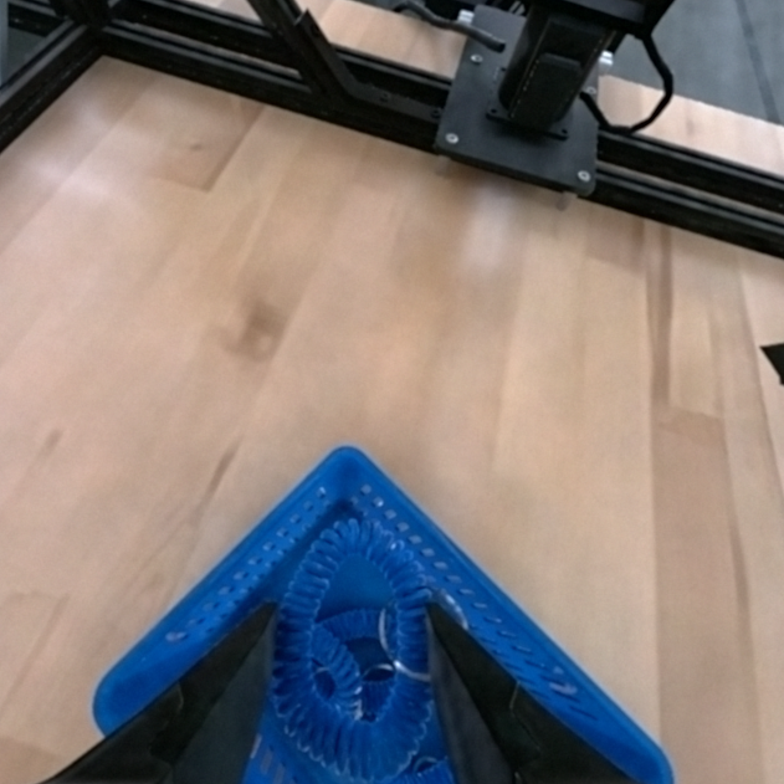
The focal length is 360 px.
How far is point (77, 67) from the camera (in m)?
0.29
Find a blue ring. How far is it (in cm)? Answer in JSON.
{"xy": [392, 743], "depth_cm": 8.6}
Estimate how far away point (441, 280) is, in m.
0.26
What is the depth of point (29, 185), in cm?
25.2
